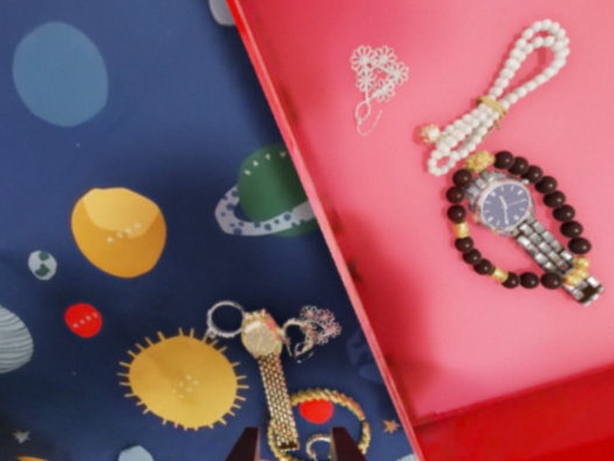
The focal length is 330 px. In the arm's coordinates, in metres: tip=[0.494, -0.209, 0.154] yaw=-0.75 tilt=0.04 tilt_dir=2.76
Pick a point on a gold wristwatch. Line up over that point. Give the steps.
Gold wristwatch: pixel (266, 341)
Where the gripper would land: (297, 311)
Error right in the picture ≈ -0.015 m
Error up in the picture ≈ -0.013 m
Picture right, in the arm's axes = (cos(yaw), sin(yaw)) = (cos(-0.75), sin(-0.75)) = (0.732, -0.682)
Picture up, in the arm's axes = (-sin(yaw), cos(yaw)) = (0.682, 0.732)
Move = error right · picture right + error up · picture up = -0.015 · (0.732, -0.682) + (-0.013) · (0.682, 0.732) = (-0.020, 0.001) m
New position = tip + move = (0.494, -0.209) + (-0.020, 0.001) = (0.474, -0.208) m
Length of the move = √((-0.020)² + 0.001²) = 0.02002 m
Lined up to begin with (within 0.02 m)? 0.02002 ≥ 0.02, so no
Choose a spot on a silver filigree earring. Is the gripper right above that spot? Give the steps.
Silver filigree earring: pixel (365, 62)
Where the gripper would land: (297, 311)
Error right in the picture ≈ 0.027 m
Error up in the picture ≈ 0.117 m
Picture right, in the arm's axes = (cos(yaw), sin(yaw)) = (cos(-0.75), sin(-0.75)) = (0.732, -0.682)
Picture up, in the arm's axes = (-sin(yaw), cos(yaw)) = (0.682, 0.732)
Move = error right · picture right + error up · picture up = 0.027 · (0.732, -0.682) + 0.117 · (0.682, 0.732) = (0.100, 0.067) m
New position = tip + move = (0.494, -0.209) + (0.100, 0.067) = (0.594, -0.142) m
Length of the move = √(0.100² + 0.067²) = 0.120 m
Lined up (within 0.02 m)? 0.120 ≥ 0.02, so no
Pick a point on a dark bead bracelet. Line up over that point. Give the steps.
Dark bead bracelet: pixel (512, 162)
Where the gripper would land: (297, 311)
Error right in the picture ≈ 0.090 m
Error up in the picture ≈ 0.078 m
Picture right, in the arm's axes = (cos(yaw), sin(yaw)) = (cos(-0.75), sin(-0.75)) = (0.732, -0.682)
Picture up, in the arm's axes = (-sin(yaw), cos(yaw)) = (0.682, 0.732)
Move = error right · picture right + error up · picture up = 0.090 · (0.732, -0.682) + 0.078 · (0.682, 0.732) = (0.119, -0.004) m
New position = tip + move = (0.494, -0.209) + (0.119, -0.004) = (0.613, -0.213) m
Length of the move = √(0.119² + (-0.004)²) = 0.119 m
Lined up to begin with (within 0.02 m)? 0.119 ≥ 0.02, so no
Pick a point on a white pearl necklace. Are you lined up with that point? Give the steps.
White pearl necklace: pixel (492, 107)
Where the gripper would land: (297, 311)
Error right in the picture ≈ 0.077 m
Error up in the picture ≈ 0.099 m
Picture right, in the arm's axes = (cos(yaw), sin(yaw)) = (cos(-0.75), sin(-0.75)) = (0.732, -0.682)
Picture up, in the arm's axes = (-sin(yaw), cos(yaw)) = (0.682, 0.732)
Move = error right · picture right + error up · picture up = 0.077 · (0.732, -0.682) + 0.099 · (0.682, 0.732) = (0.124, 0.020) m
New position = tip + move = (0.494, -0.209) + (0.124, 0.020) = (0.618, -0.189) m
Length of the move = √(0.124² + 0.020²) = 0.126 m
Lined up (within 0.02 m)? 0.126 ≥ 0.02, so no
